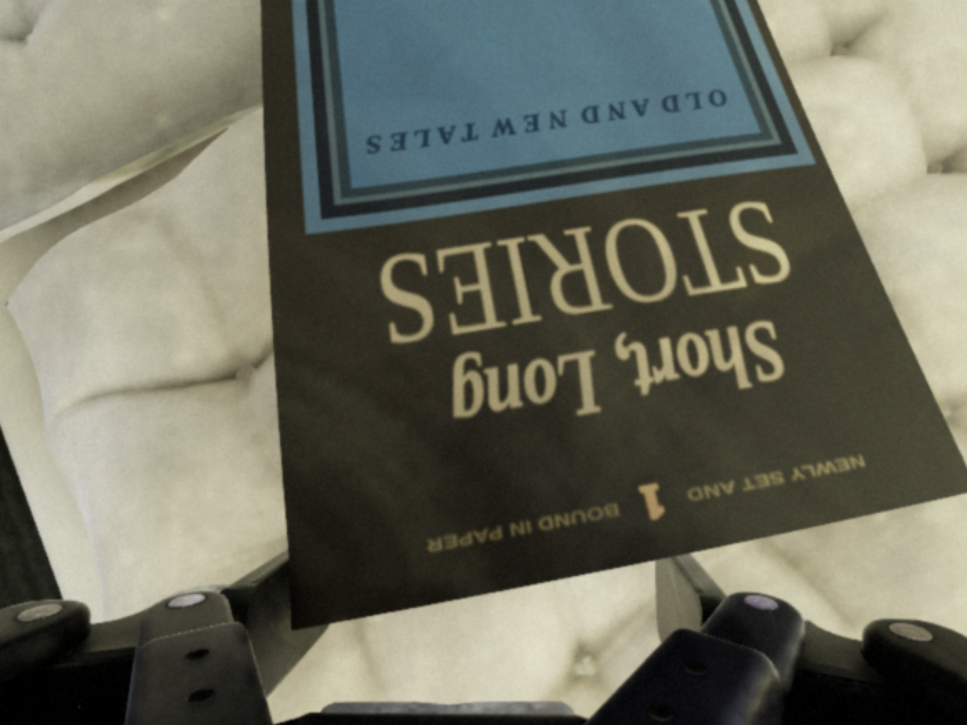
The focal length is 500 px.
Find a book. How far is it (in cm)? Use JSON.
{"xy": [504, 42], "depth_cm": 14.2}
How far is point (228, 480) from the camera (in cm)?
14.5
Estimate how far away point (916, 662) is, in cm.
6.4
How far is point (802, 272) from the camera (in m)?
0.122
